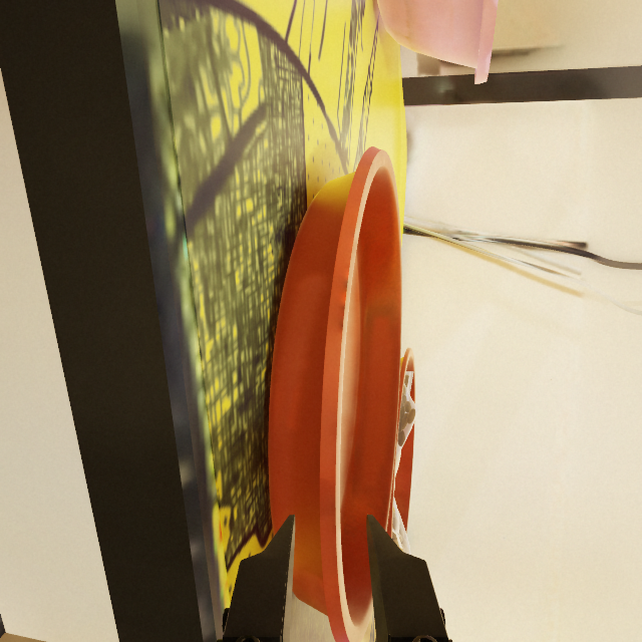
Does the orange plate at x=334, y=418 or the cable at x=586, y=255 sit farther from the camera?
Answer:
cable
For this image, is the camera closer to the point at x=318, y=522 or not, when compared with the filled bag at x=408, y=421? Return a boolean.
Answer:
True
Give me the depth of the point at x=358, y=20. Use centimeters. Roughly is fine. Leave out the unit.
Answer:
34
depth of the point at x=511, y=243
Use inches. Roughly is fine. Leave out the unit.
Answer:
24
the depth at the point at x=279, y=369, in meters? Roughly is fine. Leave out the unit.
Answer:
0.20
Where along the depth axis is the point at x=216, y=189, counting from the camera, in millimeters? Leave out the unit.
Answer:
152
